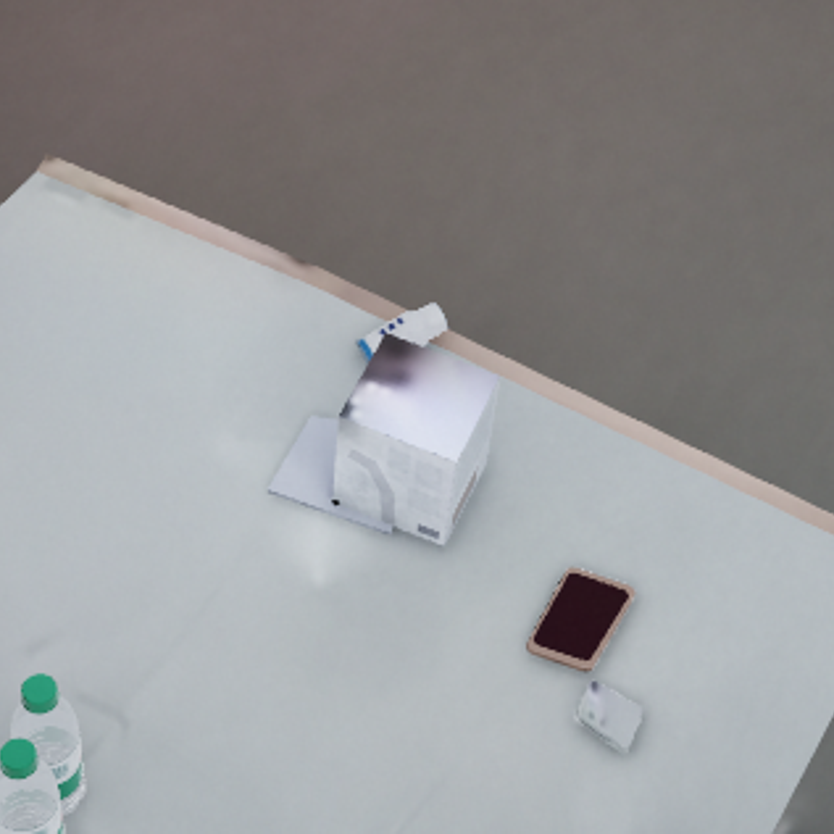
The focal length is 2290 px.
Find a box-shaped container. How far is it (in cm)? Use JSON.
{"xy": [438, 456], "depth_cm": 243.7}
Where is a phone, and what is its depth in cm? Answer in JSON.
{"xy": [577, 637], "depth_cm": 250.8}
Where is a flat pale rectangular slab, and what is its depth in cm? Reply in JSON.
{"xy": [303, 474], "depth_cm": 259.9}
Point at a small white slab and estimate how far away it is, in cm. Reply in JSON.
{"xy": [622, 716], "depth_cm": 245.3}
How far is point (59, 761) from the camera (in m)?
2.22
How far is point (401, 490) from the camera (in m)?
2.51
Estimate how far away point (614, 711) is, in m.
2.46
